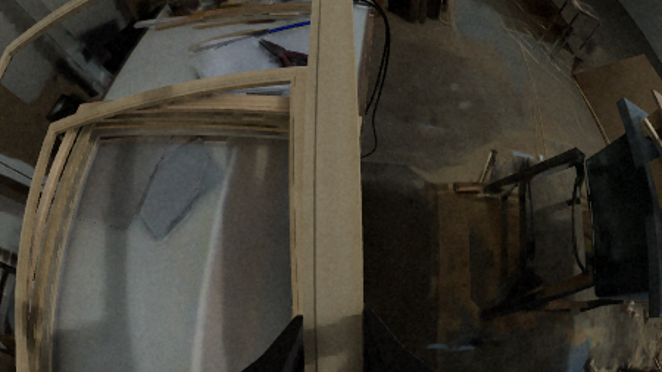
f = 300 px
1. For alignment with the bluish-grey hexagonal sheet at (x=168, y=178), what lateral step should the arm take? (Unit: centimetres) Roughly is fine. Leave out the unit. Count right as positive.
-22
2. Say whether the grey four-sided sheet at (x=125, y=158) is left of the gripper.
Yes.
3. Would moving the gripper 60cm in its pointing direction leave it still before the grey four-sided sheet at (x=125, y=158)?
No.
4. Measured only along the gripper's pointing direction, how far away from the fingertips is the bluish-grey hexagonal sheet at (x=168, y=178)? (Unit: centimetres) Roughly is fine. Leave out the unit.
26
